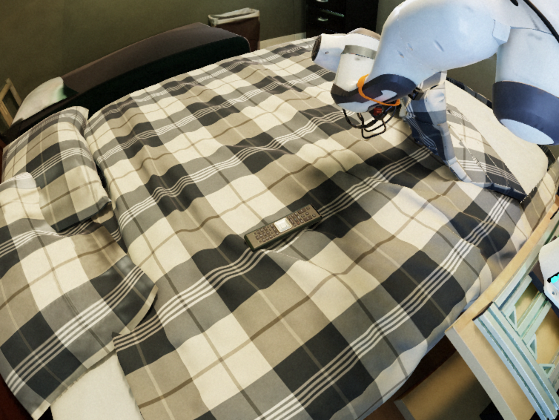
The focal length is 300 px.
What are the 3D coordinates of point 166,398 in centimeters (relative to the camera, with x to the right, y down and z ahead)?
(-21.9, 36.3, 46.2)

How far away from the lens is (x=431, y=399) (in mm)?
748

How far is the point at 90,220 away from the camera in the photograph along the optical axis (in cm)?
77.3

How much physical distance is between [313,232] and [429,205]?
0.32m

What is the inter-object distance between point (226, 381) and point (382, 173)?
0.67 metres

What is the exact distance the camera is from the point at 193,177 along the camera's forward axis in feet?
2.69

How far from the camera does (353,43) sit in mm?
519

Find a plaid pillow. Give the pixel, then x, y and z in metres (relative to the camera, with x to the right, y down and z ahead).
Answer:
(72,172), at (-0.645, -0.132, 0.766)

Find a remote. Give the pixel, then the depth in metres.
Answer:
[278,227], 0.682 metres

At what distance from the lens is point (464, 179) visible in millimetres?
759

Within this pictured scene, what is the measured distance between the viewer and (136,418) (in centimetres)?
44.7

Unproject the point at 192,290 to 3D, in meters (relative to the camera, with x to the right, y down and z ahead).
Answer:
(-0.189, 0.173, 0.606)

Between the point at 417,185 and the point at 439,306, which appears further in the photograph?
the point at 417,185

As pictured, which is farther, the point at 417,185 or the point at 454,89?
the point at 454,89

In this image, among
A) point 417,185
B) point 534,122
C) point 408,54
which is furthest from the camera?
point 417,185

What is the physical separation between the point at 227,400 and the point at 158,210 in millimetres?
505

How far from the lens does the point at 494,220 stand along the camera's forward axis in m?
0.70

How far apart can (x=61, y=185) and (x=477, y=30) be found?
40.42 inches

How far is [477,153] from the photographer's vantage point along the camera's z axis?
81.0 centimetres
